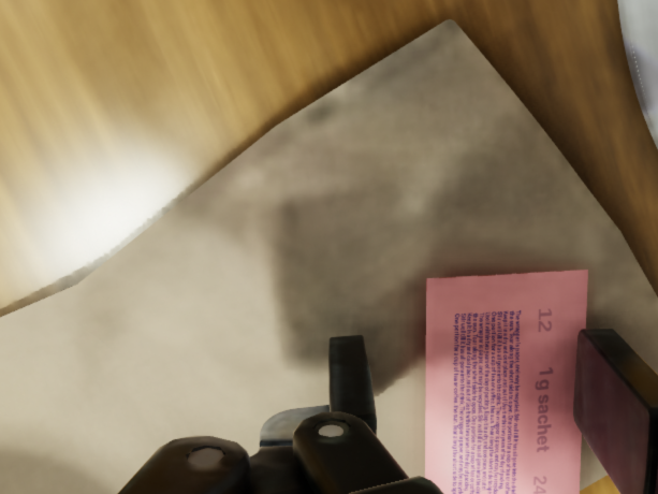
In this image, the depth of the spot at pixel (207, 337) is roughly 17.0 cm.
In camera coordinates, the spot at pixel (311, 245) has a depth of 15.8 cm.
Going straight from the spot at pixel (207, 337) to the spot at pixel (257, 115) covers 4.8 cm.
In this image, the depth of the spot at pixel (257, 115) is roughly 16.1 cm.
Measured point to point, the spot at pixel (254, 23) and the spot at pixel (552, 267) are 7.8 cm apart.
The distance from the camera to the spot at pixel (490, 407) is 17.1 cm.
